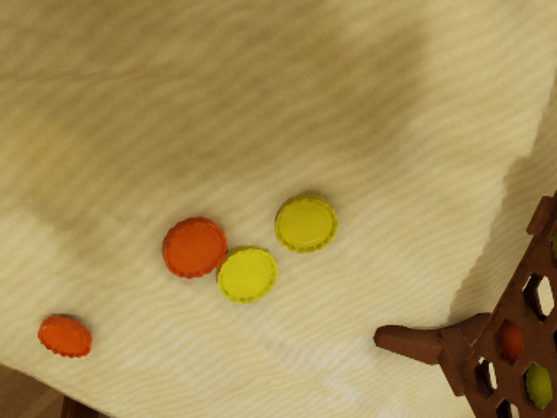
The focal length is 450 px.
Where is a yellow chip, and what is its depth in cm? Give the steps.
Position in the image: (316, 218)
Endpoints: (274, 227), (337, 219)
Size in the image = √((337 − 274)² + (227 − 219)²) = 64 px
Actual size ≈ 3.2 cm
Distance from the camera = focal length × actual size / size in the image = 450 × 3.2 / 64 = 22.5 cm
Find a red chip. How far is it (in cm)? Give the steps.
Position in the image: (202, 256)
Endpoints: (164, 259), (224, 235)
Size in the image = √((224 − 164)² + (259 − 235)²) = 65 px
Actual size ≈ 3.1 cm
Distance from the camera = focal length × actual size / size in the image = 450 × 3.1 / 65 = 21.5 cm
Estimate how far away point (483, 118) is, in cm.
19.8
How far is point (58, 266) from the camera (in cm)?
18.7
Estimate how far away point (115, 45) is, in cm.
12.7
